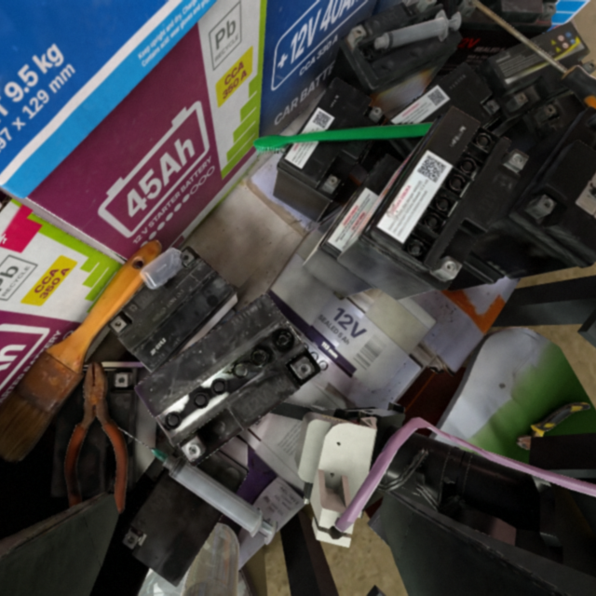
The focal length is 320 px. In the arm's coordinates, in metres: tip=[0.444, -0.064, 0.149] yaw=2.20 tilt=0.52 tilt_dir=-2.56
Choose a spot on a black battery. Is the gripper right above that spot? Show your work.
Black battery: at (206, 372)
Going straight down, the gripper lands at: (247, 406)
Offset right in the image: about -0.028 m
Offset up in the image: about 0.023 m
Image right, in the arm's axes = (cos(yaw), sin(yaw)) = (cos(2.20), sin(2.20)) = (-0.589, 0.808)
Image up, in the arm's axes = (-sin(yaw), cos(yaw)) = (-0.808, -0.589)
Move = offset right * image right + offset up * image up = -0.028 * (-0.589, 0.808) + 0.023 * (-0.808, -0.589) = (-0.002, -0.036) m
New position = tip + move = (0.444, -0.064) + (-0.002, -0.036) = (0.442, -0.100) m
Distance to move = sqrt((-0.002)^2 + (-0.036)^2) = 0.036 m
Lined up (within 0.02 m)? 0.036 >= 0.02, so no
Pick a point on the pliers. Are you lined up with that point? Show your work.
Pliers: at (97, 391)
Going straight down, the gripper lands at: (247, 406)
Offset right in the image: about -0.135 m
Offset up in the image: about -0.002 m
Image right, in the arm's axes = (cos(yaw), sin(yaw)) = (cos(2.20), sin(2.20)) = (-0.589, 0.808)
Image up, in the arm's axes = (-sin(yaw), cos(yaw)) = (-0.808, -0.589)
Move = offset right * image right + offset up * image up = -0.135 * (-0.589, 0.808) + (-0.002) * (-0.808, -0.589) = (0.081, -0.108) m
New position = tip + move = (0.444, -0.064) + (0.081, -0.108) = (0.525, -0.172) m
Distance to move = sqrt(0.081^2 + (-0.108)^2) = 0.135 m
Lined up (within 0.02 m)? 0.135 >= 0.02, so no
